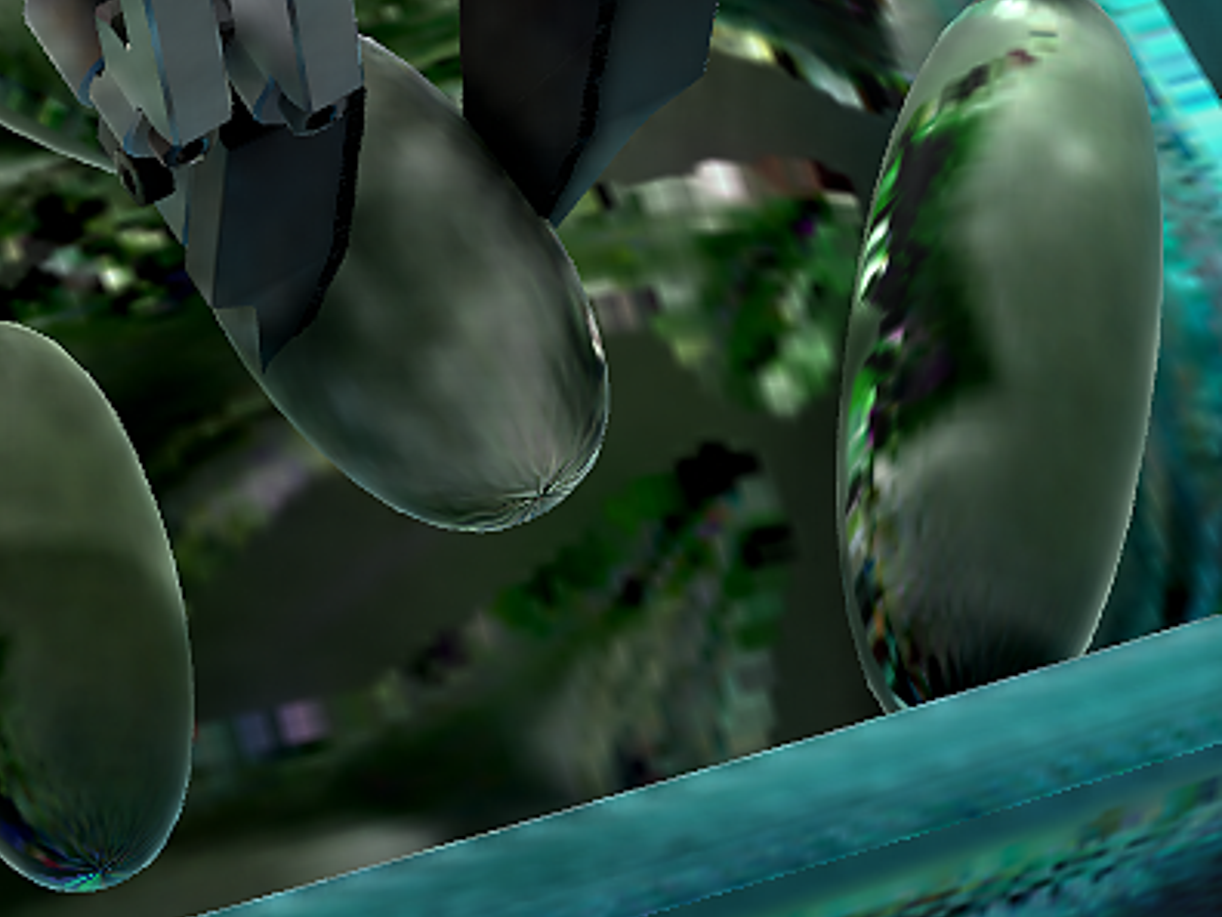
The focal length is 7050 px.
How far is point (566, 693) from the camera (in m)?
0.72
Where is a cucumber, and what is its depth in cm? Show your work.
Pixel: (461, 313)
Edges: (281, 412), (533, 208)
Size in the image = sqrt((533 - 281)^2 + (412 - 208)^2) = 324 px
Real size ≈ 2.9 cm
Distance from the camera = focal length * real size / size in the image = 7050 * 2.9 / 324 = 63.1 cm
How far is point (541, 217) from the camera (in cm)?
63.5
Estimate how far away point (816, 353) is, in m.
0.73
